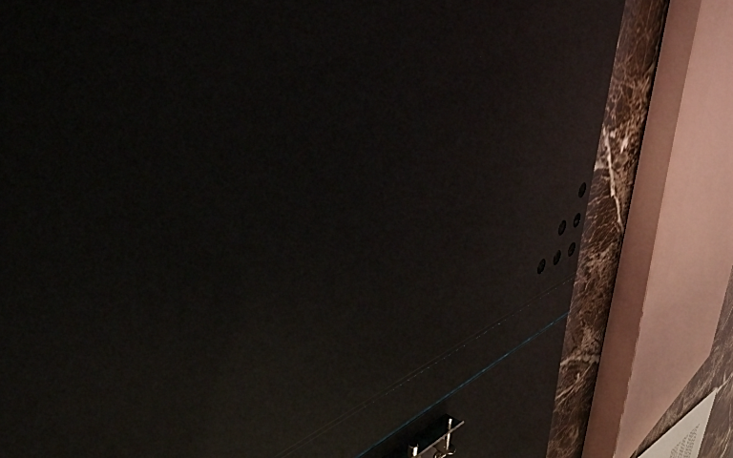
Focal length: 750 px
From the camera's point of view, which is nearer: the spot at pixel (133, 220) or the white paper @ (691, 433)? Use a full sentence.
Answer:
The nearer to the camera, of the spot at pixel (133, 220) and the white paper @ (691, 433), is the spot at pixel (133, 220).
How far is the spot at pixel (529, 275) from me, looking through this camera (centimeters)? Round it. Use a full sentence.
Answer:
Relative to the camera, the spot at pixel (529, 275) sits at a depth of 33 cm.
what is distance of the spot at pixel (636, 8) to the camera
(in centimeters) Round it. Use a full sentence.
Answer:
Relative to the camera, the spot at pixel (636, 8) sits at a depth of 34 cm.
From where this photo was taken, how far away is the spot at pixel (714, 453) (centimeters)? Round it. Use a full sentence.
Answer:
The spot at pixel (714, 453) lies at roughly 82 cm from the camera.
